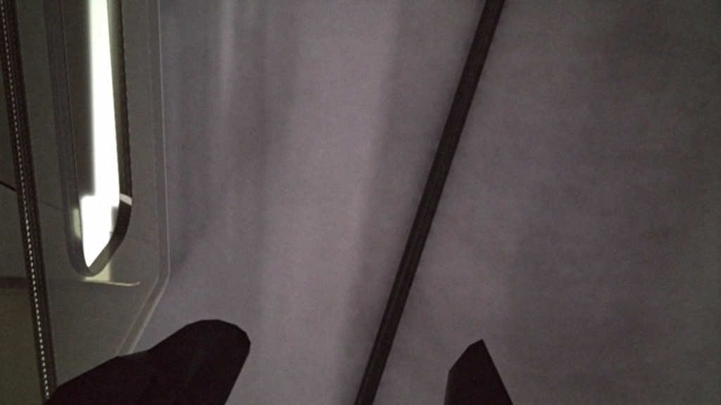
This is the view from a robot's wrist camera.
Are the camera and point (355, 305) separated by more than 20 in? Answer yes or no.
No
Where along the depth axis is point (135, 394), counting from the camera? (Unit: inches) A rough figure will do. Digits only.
3
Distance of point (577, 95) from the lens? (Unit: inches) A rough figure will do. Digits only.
7
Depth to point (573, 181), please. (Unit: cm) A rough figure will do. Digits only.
19
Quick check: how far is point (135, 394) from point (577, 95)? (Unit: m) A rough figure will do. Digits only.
0.13
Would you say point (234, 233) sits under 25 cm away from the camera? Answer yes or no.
Yes
